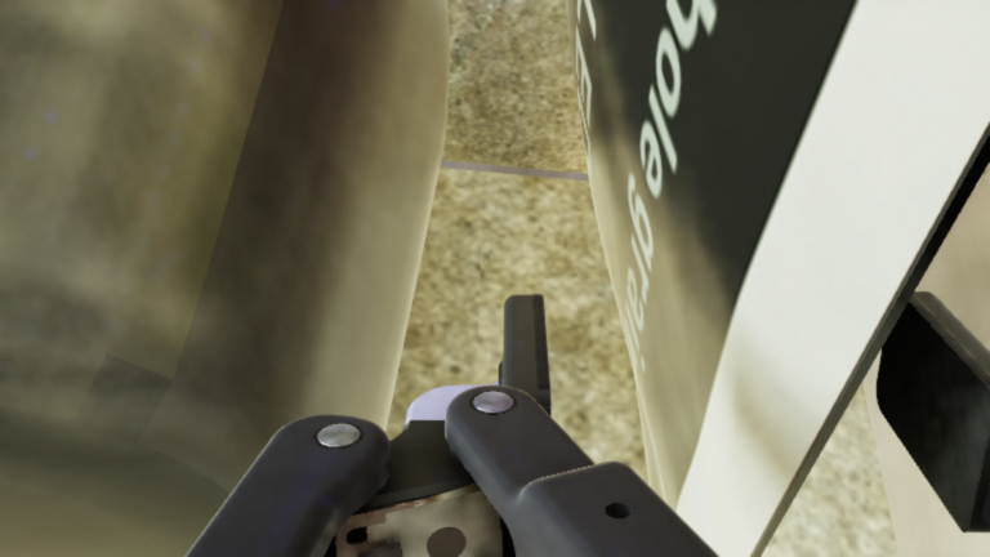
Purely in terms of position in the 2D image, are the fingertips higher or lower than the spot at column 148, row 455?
Higher
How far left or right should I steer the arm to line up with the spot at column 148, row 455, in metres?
0.111 m to the left
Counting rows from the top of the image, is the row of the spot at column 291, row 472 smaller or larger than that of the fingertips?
Larger
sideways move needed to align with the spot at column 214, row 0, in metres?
0.107 m to the left
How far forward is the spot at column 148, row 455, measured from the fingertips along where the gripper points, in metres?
Roughly 0.025 m
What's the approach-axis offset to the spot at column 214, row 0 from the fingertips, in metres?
Roughly 0.094 m
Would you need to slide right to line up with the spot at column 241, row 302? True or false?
False
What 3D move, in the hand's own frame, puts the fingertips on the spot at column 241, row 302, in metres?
0.095 m to the left, 0.018 m down, 0.051 m forward
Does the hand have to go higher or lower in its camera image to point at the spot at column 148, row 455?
Down
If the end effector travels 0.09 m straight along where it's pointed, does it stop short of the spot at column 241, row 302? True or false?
False
